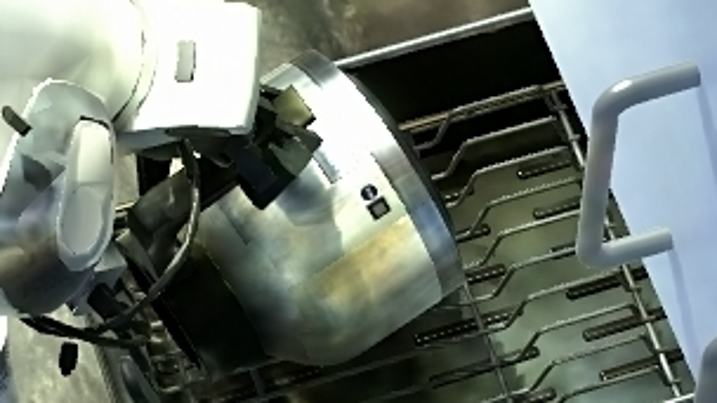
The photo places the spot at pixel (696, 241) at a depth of 101 centimeters.
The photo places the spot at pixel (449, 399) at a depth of 209 centimeters.
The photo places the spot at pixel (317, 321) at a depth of 191 centimeters.
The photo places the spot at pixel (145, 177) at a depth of 208 centimeters.
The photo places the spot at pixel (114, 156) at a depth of 161 centimeters.
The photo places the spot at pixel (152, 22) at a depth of 167 centimeters.
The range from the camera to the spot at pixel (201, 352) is 192 centimeters.
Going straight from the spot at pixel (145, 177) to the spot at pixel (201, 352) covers 19 centimeters.
